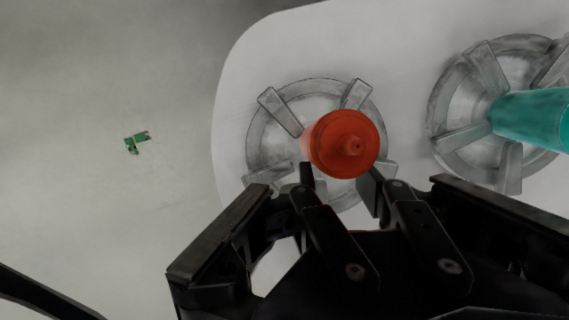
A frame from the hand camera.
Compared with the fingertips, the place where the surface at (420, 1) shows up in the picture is higher.
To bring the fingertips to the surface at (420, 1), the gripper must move 3 in right, 4 in up and 4 in forward.
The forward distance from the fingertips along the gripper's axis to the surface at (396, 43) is 4 in.
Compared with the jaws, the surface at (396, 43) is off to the right.
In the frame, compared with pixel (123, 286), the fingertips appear higher.
